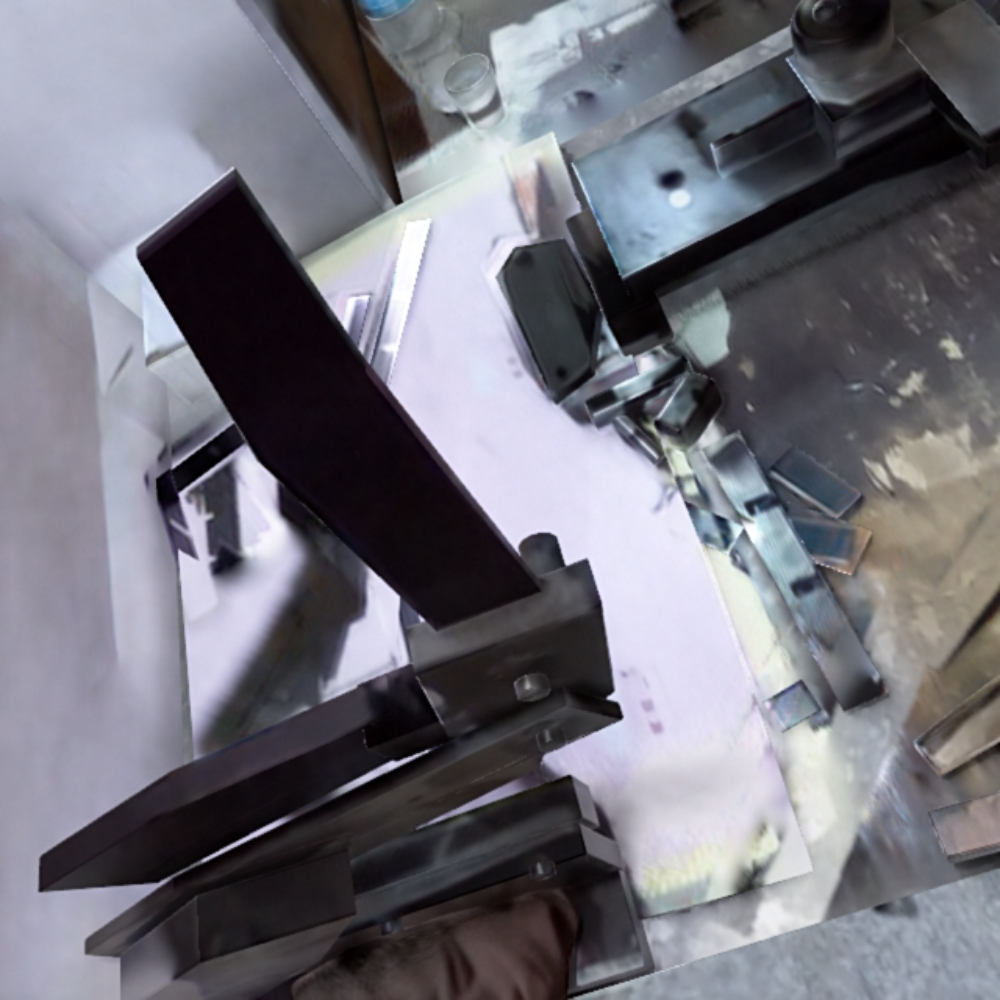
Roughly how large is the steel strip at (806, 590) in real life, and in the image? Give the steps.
True size ~ 18.4 cm
Endpoints: (723, 437), (866, 701)
Apparent size = sqrt((866 - 723)**2 + (701 - 437)**2) = 300 px
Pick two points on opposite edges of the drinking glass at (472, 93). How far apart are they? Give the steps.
True size ~ 4.4 cm
Endpoints: (454, 99), (498, 85)
Apparent size = sqrt((498 - 454)**2 + (99 - 85)**2) = 46 px
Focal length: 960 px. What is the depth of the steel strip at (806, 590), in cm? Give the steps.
Distance = focal length * true size / apparent size = 960 * 18.4 / 300 = 58.9 cm
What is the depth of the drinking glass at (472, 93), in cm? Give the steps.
Distance = focal length * true size / apparent size = 960 * 4.4 / 46 = 91.8 cm
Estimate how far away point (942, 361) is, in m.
0.582
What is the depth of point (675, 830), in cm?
51.6
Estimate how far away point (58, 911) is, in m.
0.525
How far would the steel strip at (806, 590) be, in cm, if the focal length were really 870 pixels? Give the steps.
Distance = focal length * true size / apparent size = 870 * 18.4 / 300 = 53.4 cm
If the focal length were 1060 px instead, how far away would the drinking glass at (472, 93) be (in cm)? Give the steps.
Distance = focal length * true size / apparent size = 1060 * 4.4 / 46 = 101.4 cm
